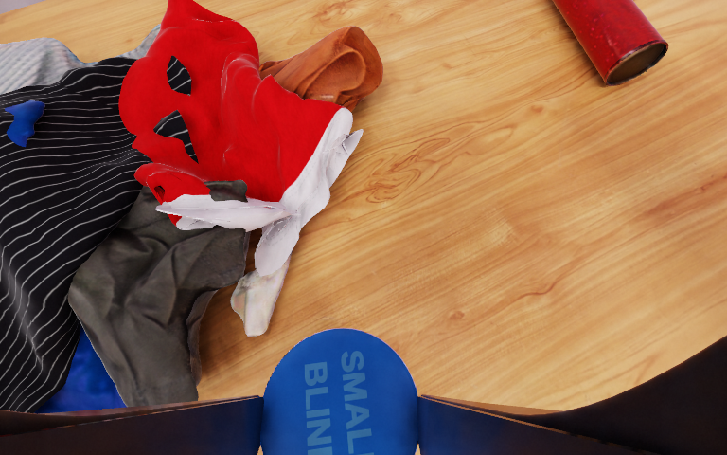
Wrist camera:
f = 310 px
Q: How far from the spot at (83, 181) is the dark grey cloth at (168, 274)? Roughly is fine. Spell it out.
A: Three inches
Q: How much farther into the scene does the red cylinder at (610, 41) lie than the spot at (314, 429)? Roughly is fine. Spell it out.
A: Six inches
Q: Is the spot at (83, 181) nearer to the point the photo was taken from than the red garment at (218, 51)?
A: Yes
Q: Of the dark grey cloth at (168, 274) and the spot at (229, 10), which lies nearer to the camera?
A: The dark grey cloth at (168, 274)
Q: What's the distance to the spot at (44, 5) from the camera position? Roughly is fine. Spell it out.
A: Twelve inches
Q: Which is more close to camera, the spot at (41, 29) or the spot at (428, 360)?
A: The spot at (428, 360)
